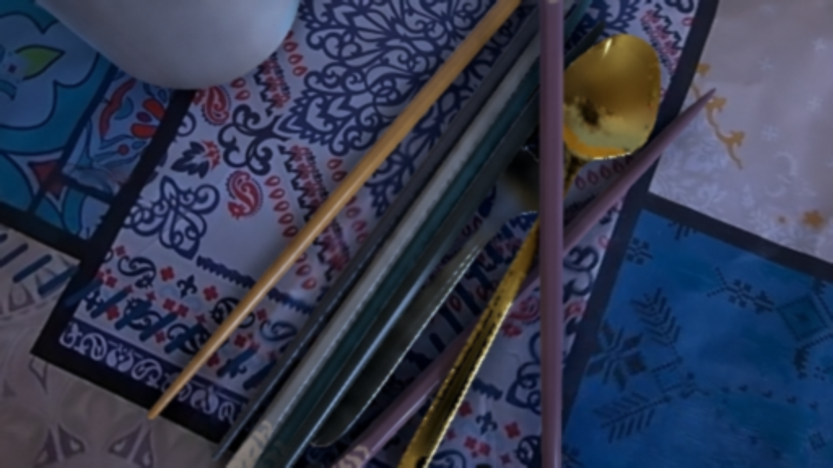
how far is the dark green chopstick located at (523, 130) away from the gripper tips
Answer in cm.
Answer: 12.2cm.
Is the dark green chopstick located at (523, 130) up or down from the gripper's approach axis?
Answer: Up.
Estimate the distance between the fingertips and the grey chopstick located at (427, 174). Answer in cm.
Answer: 10.5cm.
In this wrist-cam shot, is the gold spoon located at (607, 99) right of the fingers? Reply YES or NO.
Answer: YES.
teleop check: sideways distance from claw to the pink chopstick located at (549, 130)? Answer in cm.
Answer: 4.7cm to the right.
